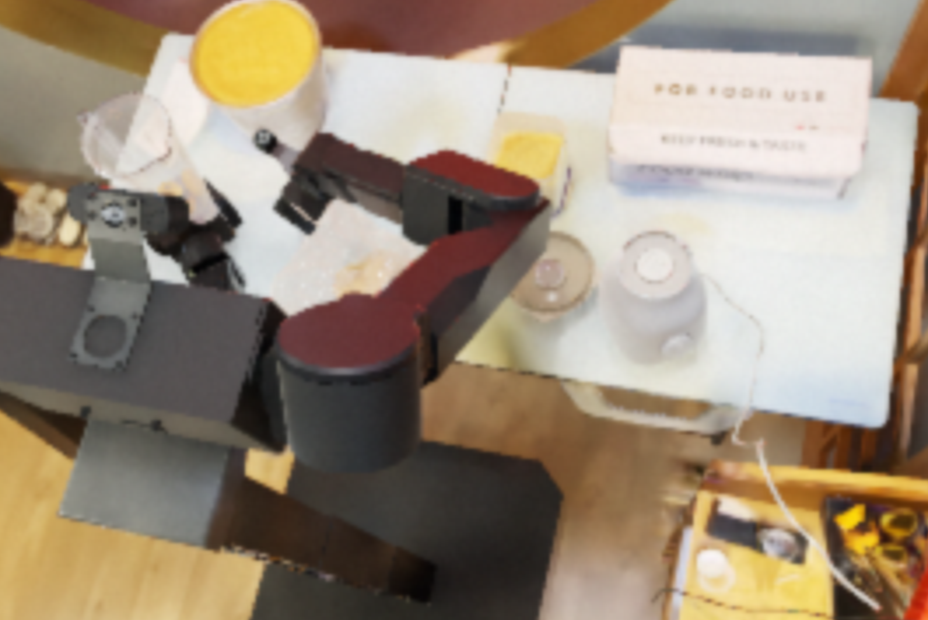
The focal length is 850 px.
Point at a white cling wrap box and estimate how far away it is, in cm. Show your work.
Position in the image: (684, 110)
Opposite edges: (609, 115), (868, 132)
Apparent size = √((868 - 609)² + (132 - 115)²) = 260 px
Real size ≈ 34.1 cm
Depth = focal length × real size / apparent size = 850 × 34.1 / 260 = 111.5 cm
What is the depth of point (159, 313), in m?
0.71
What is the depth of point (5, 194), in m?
2.38
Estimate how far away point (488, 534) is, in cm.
179.7
